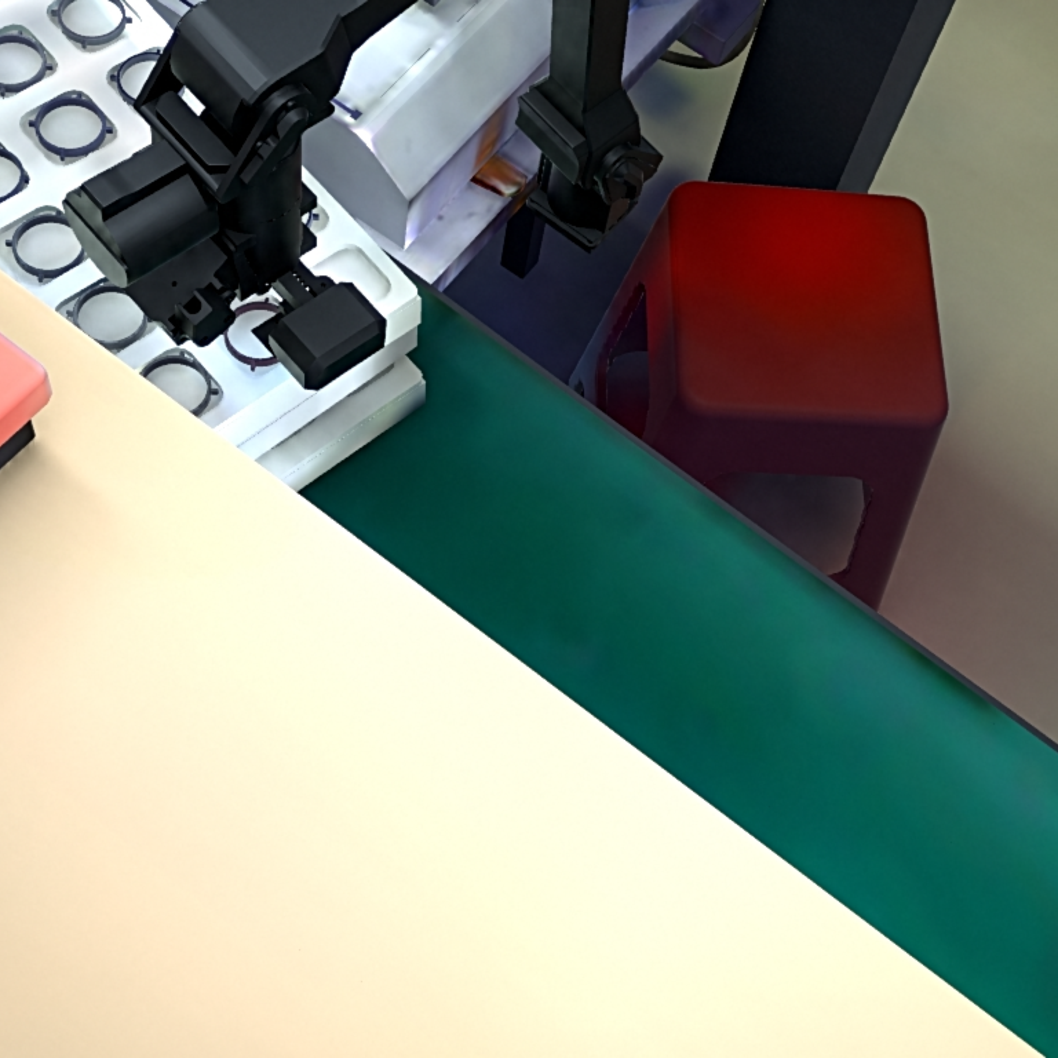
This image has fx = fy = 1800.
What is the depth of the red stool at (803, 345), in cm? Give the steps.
True span ≈ 32.0 cm
Edges: (736, 471), (885, 195)
Span in the image = √((885 - 736)² + (471 - 195)²) = 314 px
Depth = focal length × true span / span in the image = 1800 × 32.0 / 314 = 183.4 cm
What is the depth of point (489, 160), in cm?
154.1
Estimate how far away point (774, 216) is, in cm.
176.9
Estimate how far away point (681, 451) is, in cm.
172.1
